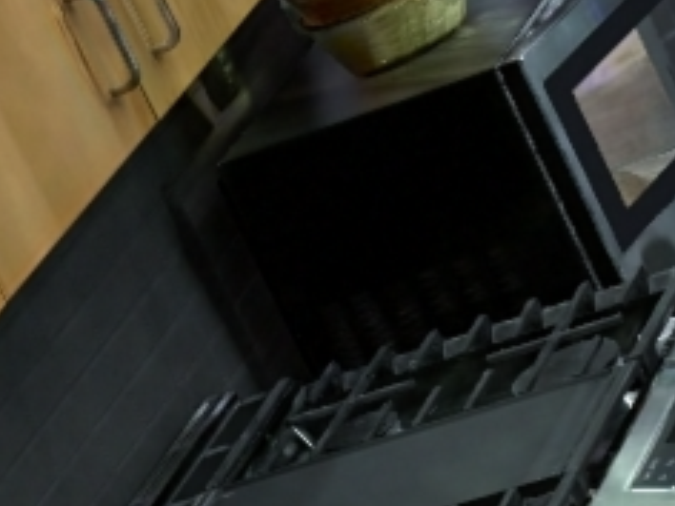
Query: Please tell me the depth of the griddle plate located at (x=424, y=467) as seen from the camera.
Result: roughly 4.39 meters
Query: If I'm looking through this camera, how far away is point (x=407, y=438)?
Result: roughly 4.48 meters
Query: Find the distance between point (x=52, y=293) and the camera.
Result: roughly 4.64 meters
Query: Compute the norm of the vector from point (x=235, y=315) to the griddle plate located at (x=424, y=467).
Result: roughly 0.63 meters
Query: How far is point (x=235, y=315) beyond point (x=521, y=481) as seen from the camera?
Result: roughly 0.73 meters
